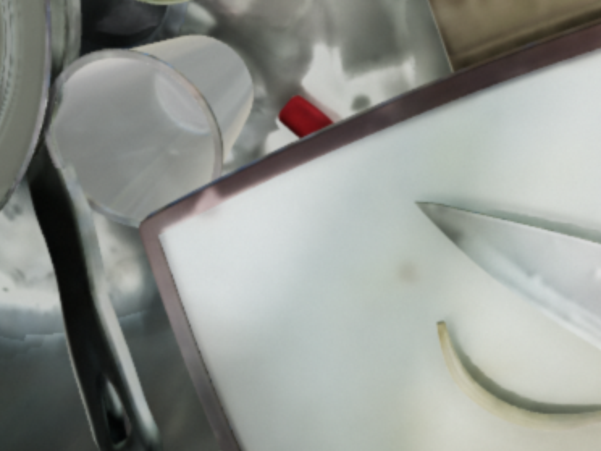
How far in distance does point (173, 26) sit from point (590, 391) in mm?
303

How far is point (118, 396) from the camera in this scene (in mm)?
378

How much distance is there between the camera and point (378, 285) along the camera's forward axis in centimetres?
29.6

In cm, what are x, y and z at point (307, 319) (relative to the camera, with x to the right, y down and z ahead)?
(0.3, 3.3, 30.8)

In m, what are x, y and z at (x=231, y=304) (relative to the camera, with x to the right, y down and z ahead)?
(-0.024, 0.028, 0.313)

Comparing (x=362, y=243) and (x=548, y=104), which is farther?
(x=362, y=243)

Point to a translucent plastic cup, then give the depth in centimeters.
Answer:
[151,146], 47.3 centimeters

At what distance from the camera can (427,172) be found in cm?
27.8

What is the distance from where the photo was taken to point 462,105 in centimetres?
26.7

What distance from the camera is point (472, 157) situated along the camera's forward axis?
27.2 cm

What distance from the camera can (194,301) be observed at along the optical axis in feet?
1.036

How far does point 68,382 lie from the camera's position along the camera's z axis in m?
0.500

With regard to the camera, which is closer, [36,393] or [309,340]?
[309,340]

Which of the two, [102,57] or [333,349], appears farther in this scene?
[102,57]

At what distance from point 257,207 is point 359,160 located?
0.040 meters

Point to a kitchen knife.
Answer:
(559, 273)

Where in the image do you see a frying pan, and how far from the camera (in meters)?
[75, 270], 0.408 meters

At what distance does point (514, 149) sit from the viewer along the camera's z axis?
268 millimetres

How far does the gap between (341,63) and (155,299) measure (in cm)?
18.3

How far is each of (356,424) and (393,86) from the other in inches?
8.20
